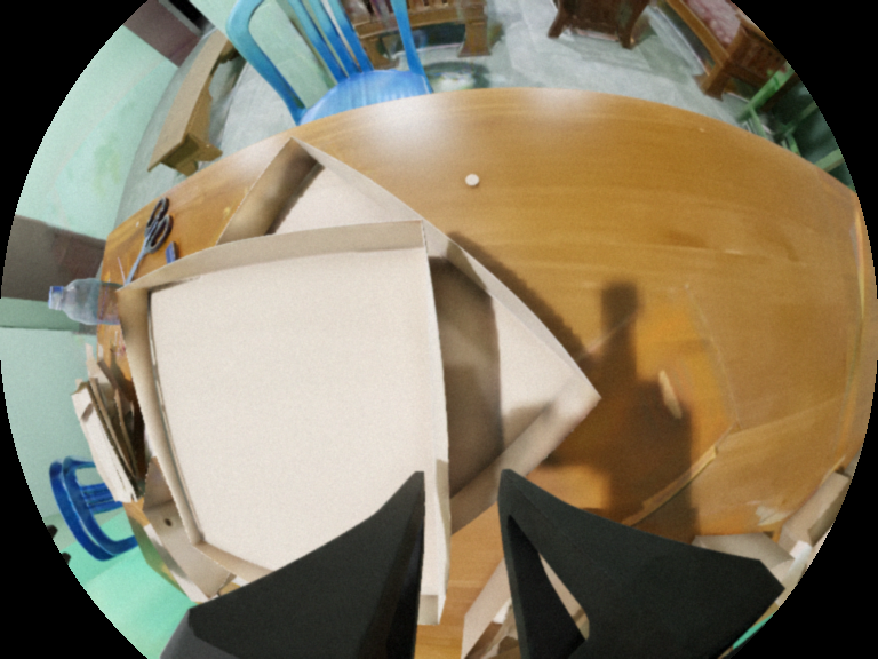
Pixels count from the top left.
**Question:** After a 3 centimeters push forward along its pointing axis, is the end effector still shy of the spot at (425, 435)? Yes or no?
**Answer:** No

**Question:** After a 4 centimeters push forward along its pointing axis, is the end effector still shy of the spot at (334, 245)? Yes or no?
**Answer:** No

**Question:** After a 1.9 centimeters push forward along its pointing axis, is the end effector still shy of the spot at (556, 380)? Yes or no?
**Answer:** Yes

**Question:** The spot at (556, 380) sideways from the fingers: how far?
**Answer:** 4.2 centimeters to the right

